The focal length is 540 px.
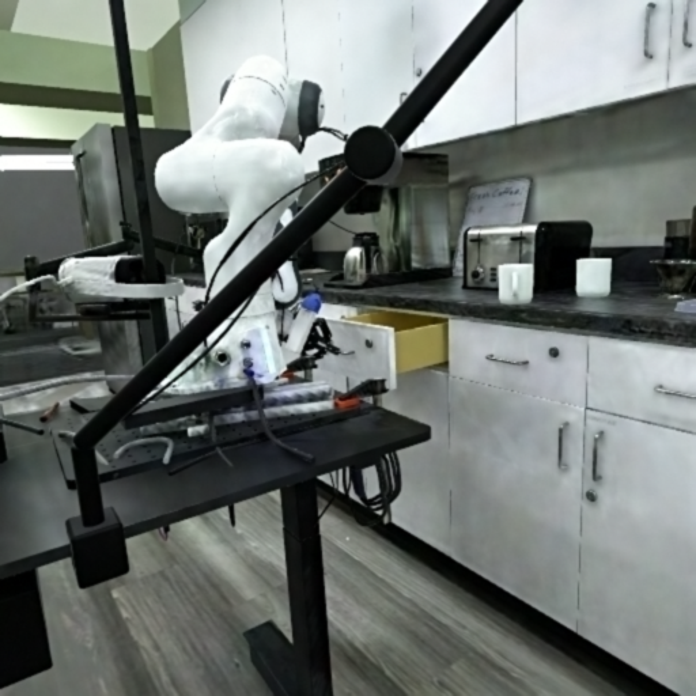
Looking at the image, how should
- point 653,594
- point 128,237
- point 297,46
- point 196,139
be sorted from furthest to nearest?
point 297,46 → point 128,237 → point 653,594 → point 196,139

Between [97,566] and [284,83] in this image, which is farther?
[284,83]

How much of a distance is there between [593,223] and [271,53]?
1638 millimetres

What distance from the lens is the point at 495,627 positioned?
146.3 cm

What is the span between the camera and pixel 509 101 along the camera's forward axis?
1512 mm

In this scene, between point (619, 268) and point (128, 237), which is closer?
point (128, 237)

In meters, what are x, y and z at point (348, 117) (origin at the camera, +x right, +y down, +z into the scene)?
(0.003, -0.886, 2.088)

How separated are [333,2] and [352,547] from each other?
6.569ft

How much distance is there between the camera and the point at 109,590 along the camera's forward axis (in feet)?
5.62

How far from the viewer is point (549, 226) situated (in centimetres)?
139.6

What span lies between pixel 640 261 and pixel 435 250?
2.212 feet

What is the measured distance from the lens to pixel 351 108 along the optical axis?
6.777 feet

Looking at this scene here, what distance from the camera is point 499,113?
154.3cm

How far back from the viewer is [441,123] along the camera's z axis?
172.2cm

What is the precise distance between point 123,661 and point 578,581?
1165 mm

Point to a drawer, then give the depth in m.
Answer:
(541,364), 1.237 m

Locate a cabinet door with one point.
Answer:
(503, 481)

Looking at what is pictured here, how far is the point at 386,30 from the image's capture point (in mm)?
1848

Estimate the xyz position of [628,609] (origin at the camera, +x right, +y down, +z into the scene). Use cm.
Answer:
(59.9, 55.9, 115.9)
